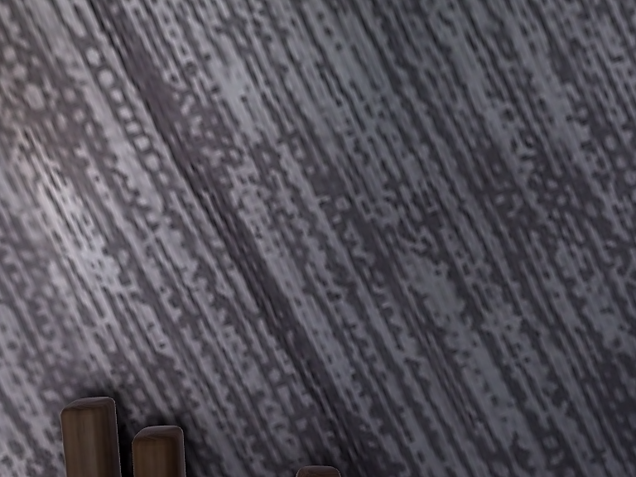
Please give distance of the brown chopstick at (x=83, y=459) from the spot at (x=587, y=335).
Approximately 82 mm.
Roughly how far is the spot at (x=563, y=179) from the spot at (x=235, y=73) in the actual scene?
Approximately 55 mm.
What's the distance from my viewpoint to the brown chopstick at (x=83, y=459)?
Approximately 95 mm.
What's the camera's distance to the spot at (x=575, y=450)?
Approximately 103 mm.
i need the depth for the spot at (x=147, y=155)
Approximately 100 mm.
